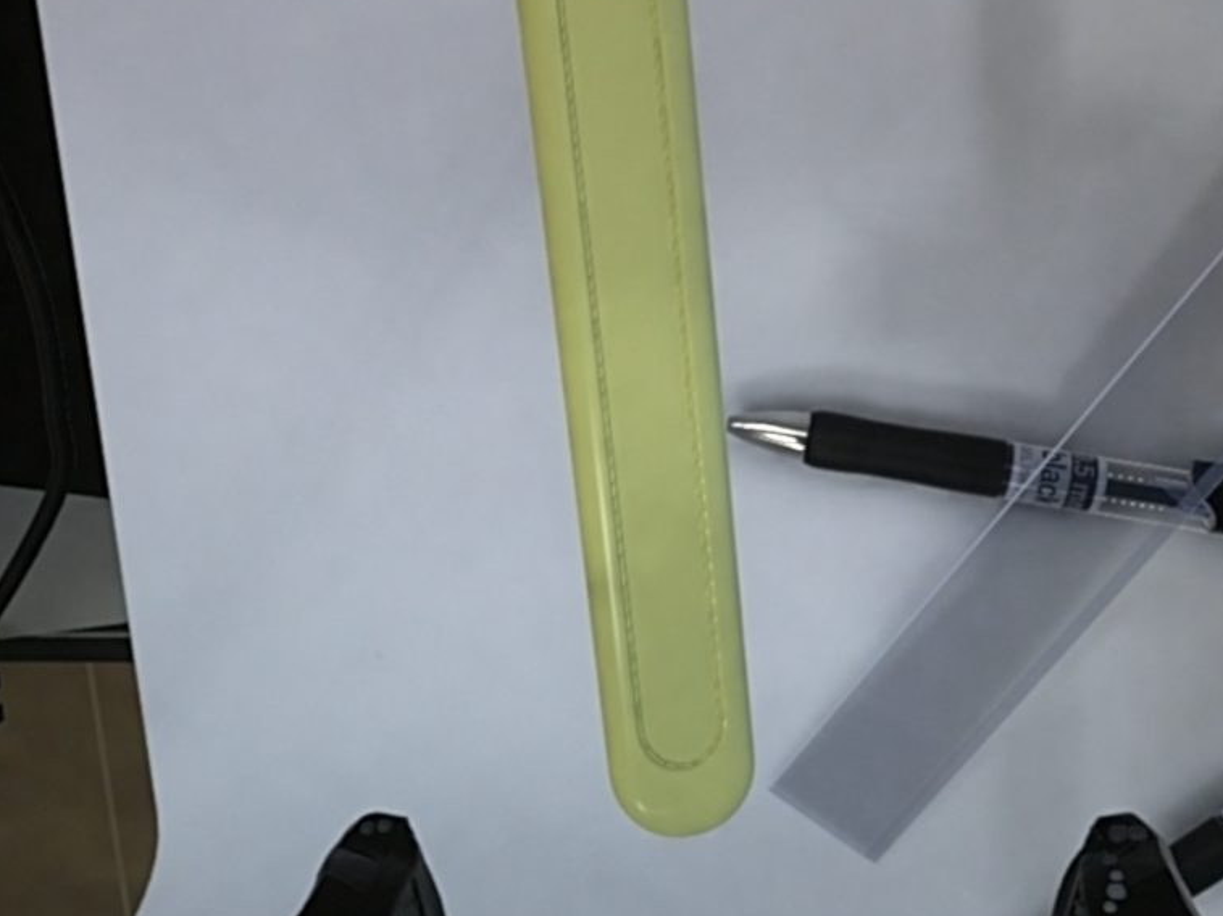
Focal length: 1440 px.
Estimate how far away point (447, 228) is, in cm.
27.4
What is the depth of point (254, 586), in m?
0.290
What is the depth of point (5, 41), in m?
0.744
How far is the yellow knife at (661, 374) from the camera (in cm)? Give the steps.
True span ~ 1.4 cm
Endpoints: (563, 386), (719, 367)
Apparent span = sqrt((719 - 563)**2 + (386 - 367)**2) = 157 px
Depth = focal length * true span / apparent span = 1440 * 1.4 / 157 = 12.8 cm
